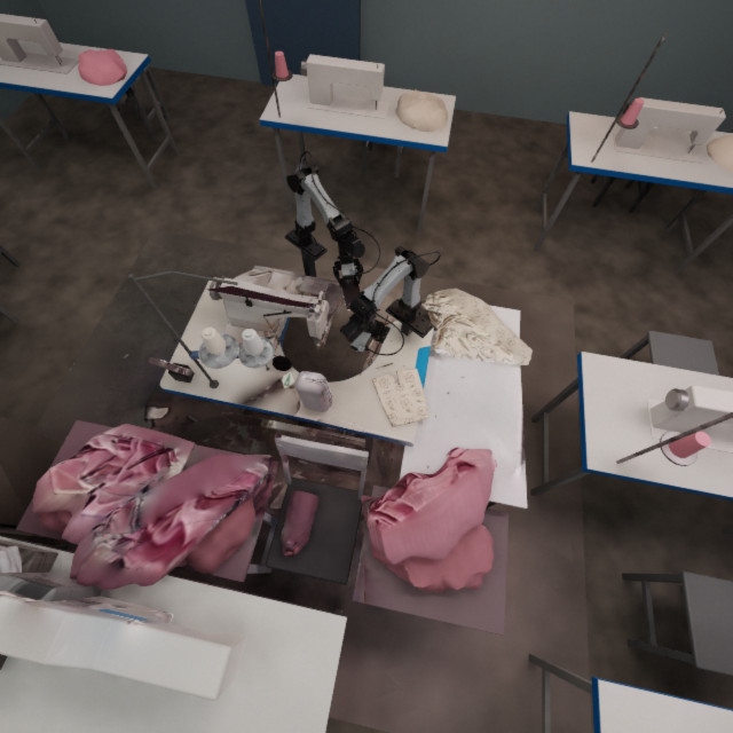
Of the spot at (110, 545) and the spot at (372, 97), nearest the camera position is the spot at (110, 545).
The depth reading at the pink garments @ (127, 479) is 4.9 ft.
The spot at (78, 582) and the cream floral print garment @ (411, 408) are 4.2 ft apart.
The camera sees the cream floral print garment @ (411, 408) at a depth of 5.5 ft.
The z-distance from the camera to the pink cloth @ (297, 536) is 5.4 ft.
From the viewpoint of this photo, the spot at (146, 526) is 4.4 ft away.
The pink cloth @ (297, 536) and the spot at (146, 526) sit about 1.9 ft from each other.
